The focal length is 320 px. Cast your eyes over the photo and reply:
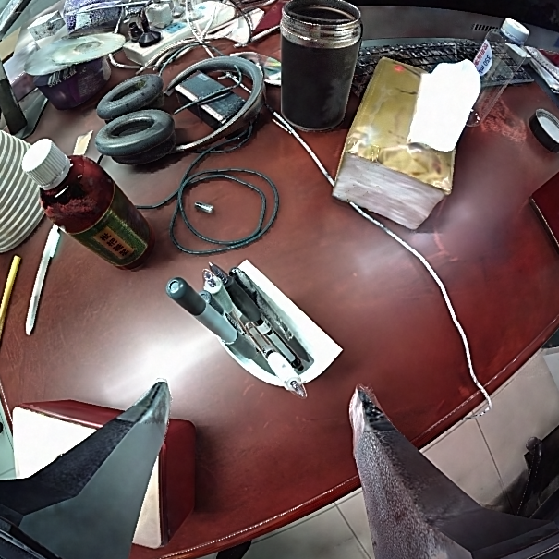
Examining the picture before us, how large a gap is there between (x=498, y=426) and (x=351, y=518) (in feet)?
2.030

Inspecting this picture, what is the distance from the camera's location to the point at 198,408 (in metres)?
0.274

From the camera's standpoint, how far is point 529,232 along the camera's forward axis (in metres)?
0.322

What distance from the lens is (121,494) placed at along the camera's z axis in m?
0.067

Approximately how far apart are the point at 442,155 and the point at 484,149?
0.194m

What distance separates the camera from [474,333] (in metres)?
0.288

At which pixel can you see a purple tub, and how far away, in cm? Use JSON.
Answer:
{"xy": [51, 66], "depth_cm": 29.8}

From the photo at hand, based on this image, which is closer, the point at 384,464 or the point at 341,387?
the point at 384,464

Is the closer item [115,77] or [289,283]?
[289,283]

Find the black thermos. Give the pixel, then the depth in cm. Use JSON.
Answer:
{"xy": [306, 27], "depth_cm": 22.3}

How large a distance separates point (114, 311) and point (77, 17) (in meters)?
0.602

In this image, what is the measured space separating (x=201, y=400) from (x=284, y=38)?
360 mm

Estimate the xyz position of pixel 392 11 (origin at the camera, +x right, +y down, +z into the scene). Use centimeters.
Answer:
(13.8, -34.1, 28.3)

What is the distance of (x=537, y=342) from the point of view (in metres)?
0.282

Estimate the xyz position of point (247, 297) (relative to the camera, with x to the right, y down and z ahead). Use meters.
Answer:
(-0.021, 0.012, 0.205)

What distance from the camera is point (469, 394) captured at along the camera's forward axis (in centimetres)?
27.0

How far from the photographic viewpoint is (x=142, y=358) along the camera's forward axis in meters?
0.288

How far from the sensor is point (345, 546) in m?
0.770

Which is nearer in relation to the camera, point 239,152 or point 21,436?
point 21,436

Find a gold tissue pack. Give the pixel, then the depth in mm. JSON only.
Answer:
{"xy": [391, 93], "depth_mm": 267}
